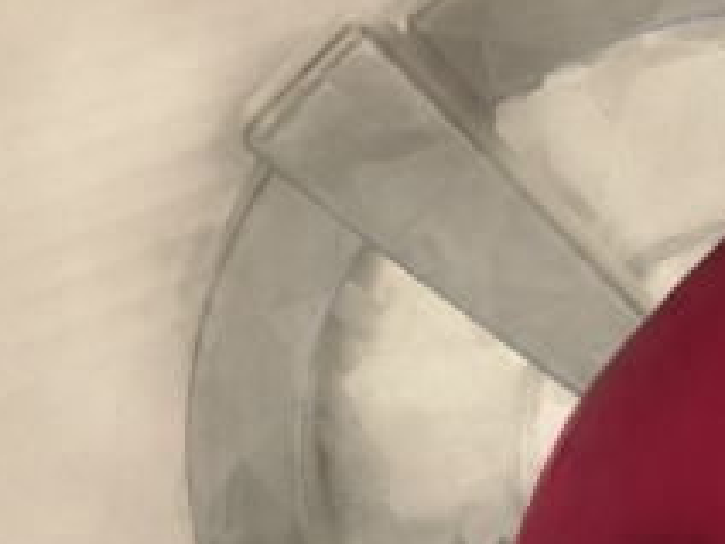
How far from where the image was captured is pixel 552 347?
247 millimetres

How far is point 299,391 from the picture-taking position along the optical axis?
0.264 metres

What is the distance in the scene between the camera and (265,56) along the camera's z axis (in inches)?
10.35

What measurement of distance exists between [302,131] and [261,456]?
4.5 centimetres

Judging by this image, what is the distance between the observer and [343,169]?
0.239m

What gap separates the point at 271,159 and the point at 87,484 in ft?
0.202

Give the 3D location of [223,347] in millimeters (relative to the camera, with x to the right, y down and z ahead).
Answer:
(-15, 8, 262)

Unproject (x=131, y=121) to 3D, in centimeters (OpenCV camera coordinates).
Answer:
(-2.5, -1.6, 26.6)

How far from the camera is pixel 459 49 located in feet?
0.815

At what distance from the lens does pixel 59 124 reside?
0.267 m

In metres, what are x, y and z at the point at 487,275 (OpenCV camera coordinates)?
(0.013, 0.000, 0.243)

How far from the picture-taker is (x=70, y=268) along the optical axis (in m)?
0.273

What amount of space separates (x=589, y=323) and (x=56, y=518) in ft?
0.244

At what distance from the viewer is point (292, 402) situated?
26.5cm

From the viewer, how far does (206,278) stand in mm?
273
